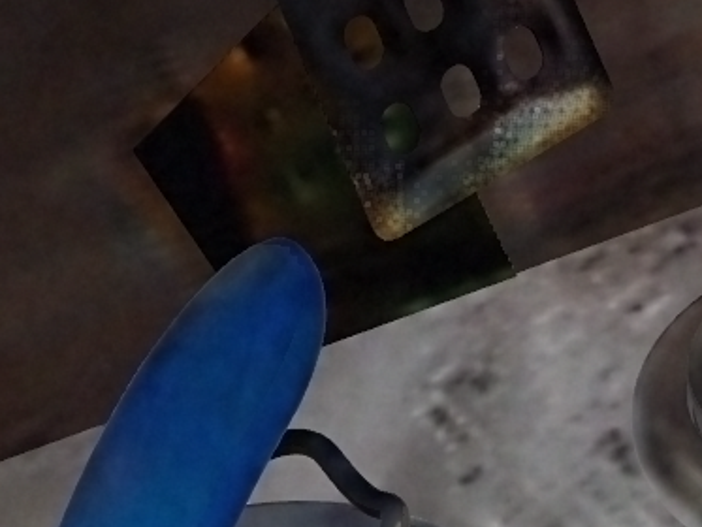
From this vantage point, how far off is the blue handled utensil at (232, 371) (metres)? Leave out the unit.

0.118

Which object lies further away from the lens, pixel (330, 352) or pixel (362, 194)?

pixel (330, 352)

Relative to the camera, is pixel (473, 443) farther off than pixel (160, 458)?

yes

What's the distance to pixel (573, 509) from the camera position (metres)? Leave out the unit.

0.169

